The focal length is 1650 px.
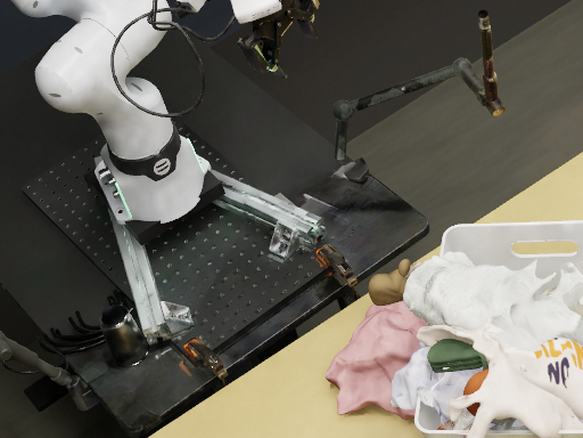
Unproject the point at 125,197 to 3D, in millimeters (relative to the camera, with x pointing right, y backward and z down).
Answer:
(-276, -2748, -35)

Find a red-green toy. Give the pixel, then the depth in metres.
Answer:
(453, 351), 2.260 metres

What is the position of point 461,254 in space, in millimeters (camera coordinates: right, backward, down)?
(247, -2393, 52)

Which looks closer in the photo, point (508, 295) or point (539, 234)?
point (508, 295)

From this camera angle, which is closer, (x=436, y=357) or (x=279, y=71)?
(x=436, y=357)

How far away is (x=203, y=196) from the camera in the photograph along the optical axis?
2.787 m

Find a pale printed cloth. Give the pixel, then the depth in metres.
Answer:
[534,402], 2.175 metres

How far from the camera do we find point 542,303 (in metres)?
2.306

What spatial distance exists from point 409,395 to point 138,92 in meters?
0.690

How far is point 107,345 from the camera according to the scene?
2.651 meters

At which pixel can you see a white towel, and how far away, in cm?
(464, 294), 231.1 cm

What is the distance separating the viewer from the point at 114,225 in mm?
2836

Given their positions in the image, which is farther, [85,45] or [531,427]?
[85,45]

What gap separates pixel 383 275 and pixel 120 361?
0.522m

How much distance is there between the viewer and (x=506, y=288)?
7.553ft

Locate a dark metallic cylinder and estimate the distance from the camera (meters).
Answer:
[130, 350], 2.645 meters

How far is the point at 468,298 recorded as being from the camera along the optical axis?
2307 mm

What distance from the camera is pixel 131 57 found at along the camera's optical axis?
8.392 ft

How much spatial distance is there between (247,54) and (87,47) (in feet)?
0.958

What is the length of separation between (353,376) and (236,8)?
60.7 centimetres

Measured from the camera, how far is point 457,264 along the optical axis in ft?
7.722
